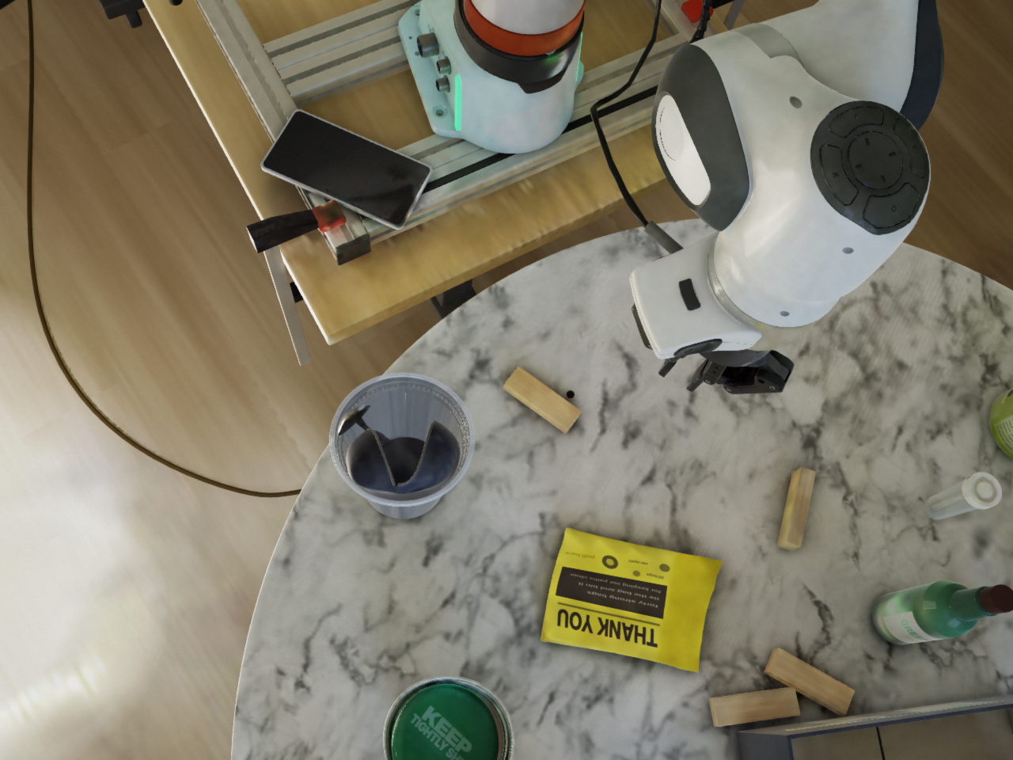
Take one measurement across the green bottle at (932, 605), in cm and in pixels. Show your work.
Physical size ~ 4.6 cm
Edge pixels: (927, 584), (940, 639)
Size in pixels = sqrt((940 - 927)**2 + (639 - 584)**2) = 57 px
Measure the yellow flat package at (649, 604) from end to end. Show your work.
Physical size ~ 14.2 cm
Edge pixels: (550, 583), (705, 616)
Size in pixels = sqrt((705 - 550)**2 + (616 - 583)**2) = 158 px
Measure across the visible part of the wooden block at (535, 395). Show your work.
Physical size ~ 7.6 cm
Edge pixels: (509, 376), (573, 422)
Size in pixels = sqrt((573 - 509)**2 + (422 - 376)**2) = 79 px
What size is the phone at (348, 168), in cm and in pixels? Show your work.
Physical size ~ 16.2 cm
Edge pixels: (277, 137), (417, 199)
Size in pixels = sqrt((417 - 277)**2 + (199 - 137)**2) = 153 px
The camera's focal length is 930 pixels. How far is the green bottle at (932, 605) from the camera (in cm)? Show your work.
Depth = focal length * physical size / size in pixels = 930 * 4.6 / 57 = 75.1 cm
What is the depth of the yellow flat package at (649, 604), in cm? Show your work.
Depth = focal length * physical size / size in pixels = 930 * 14.2 / 158 = 83.6 cm
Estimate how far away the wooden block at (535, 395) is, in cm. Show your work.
Depth = focal length * physical size / size in pixels = 930 * 7.6 / 79 = 89.5 cm
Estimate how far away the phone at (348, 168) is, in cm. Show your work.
Depth = focal length * physical size / size in pixels = 930 * 16.2 / 153 = 98.5 cm
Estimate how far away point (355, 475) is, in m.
0.709
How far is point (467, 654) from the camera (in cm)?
82.2
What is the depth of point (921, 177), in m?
0.491
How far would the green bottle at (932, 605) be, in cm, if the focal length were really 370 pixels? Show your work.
Depth = focal length * physical size / size in pixels = 370 * 4.6 / 57 = 29.9 cm
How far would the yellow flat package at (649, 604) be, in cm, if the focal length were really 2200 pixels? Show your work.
Depth = focal length * physical size / size in pixels = 2200 * 14.2 / 158 = 197.7 cm
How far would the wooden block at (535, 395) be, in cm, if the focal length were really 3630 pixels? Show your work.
Depth = focal length * physical size / size in pixels = 3630 * 7.6 / 79 = 349.2 cm
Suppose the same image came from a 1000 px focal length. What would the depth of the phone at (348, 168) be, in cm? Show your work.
Depth = focal length * physical size / size in pixels = 1000 * 16.2 / 153 = 105.9 cm
